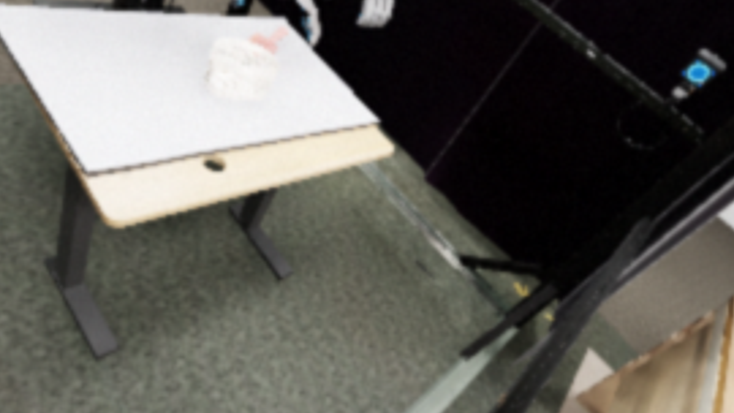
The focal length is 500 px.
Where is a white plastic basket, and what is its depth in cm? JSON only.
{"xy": [235, 93], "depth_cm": 119.5}
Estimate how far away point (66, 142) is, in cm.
92.0
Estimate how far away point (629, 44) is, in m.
1.842
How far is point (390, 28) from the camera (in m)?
2.499
